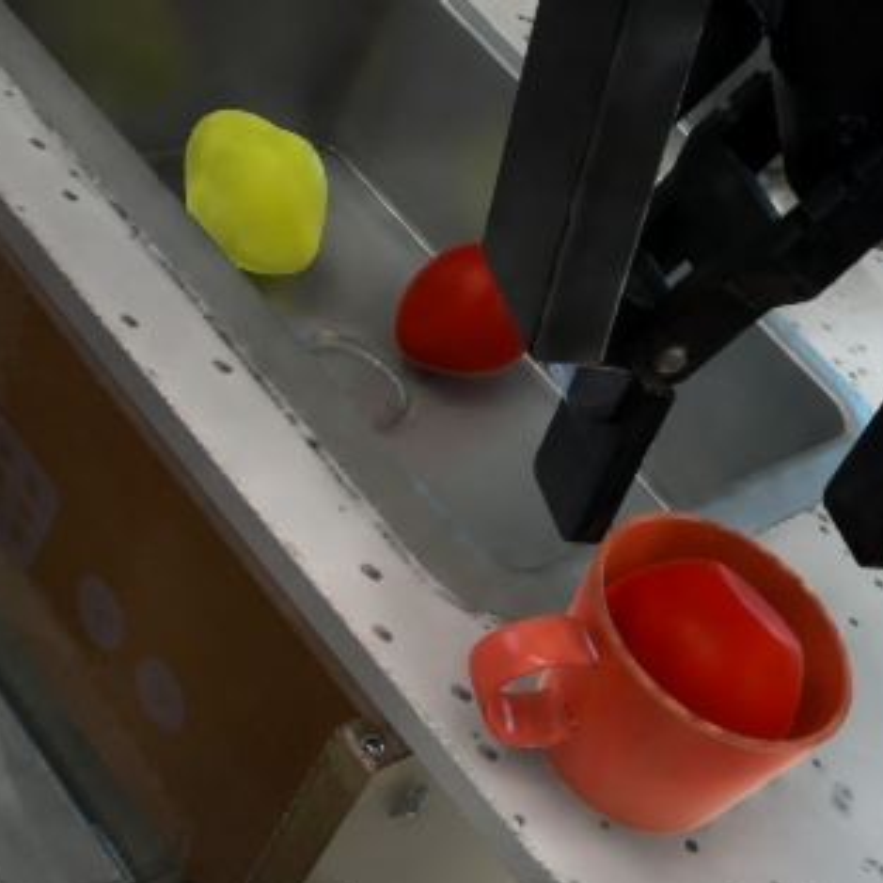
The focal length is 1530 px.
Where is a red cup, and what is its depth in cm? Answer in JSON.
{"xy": [588, 675], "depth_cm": 28.8}
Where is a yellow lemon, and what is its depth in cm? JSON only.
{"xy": [246, 162], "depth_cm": 45.0}
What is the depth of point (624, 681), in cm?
27.9
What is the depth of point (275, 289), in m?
0.475
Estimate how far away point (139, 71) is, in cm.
46.3
